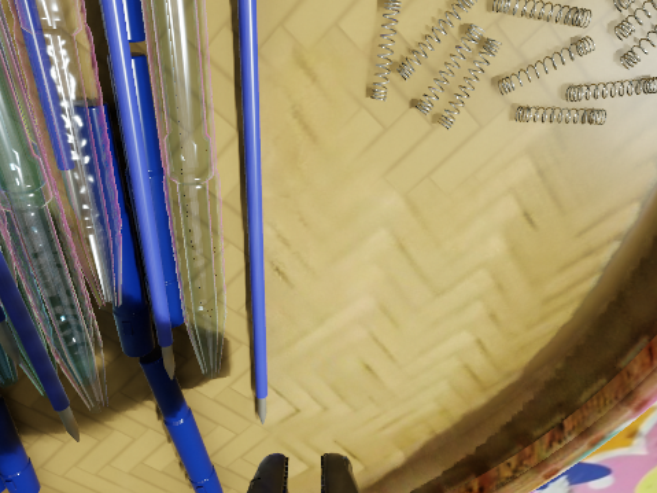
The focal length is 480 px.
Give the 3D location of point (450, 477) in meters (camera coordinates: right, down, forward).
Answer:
(0.035, 0.067, 0.137)

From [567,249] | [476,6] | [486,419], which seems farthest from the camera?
[486,419]

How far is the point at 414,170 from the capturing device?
9.9cm

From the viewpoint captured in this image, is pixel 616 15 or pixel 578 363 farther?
pixel 578 363

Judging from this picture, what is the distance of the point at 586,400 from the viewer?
0.398 feet

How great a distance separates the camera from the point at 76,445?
13.4 cm

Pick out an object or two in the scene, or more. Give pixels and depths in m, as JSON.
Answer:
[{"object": "clear pen barrel", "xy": [0, 105], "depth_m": 0.074}, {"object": "blue ink cartridge", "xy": [255, 223], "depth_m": 0.100}]

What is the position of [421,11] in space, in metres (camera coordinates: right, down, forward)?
(0.016, -0.041, 0.085)

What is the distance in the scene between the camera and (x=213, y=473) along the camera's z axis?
0.450 ft

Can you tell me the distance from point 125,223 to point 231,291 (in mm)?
28

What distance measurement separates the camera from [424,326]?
11.9 centimetres

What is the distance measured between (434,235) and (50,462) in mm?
125

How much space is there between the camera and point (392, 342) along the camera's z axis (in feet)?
0.398

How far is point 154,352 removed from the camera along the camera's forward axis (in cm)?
11.7

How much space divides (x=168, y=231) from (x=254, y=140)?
0.085ft

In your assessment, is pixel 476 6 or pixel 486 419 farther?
pixel 486 419

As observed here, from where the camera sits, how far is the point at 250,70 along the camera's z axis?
8.6 centimetres

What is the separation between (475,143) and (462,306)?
0.041 meters
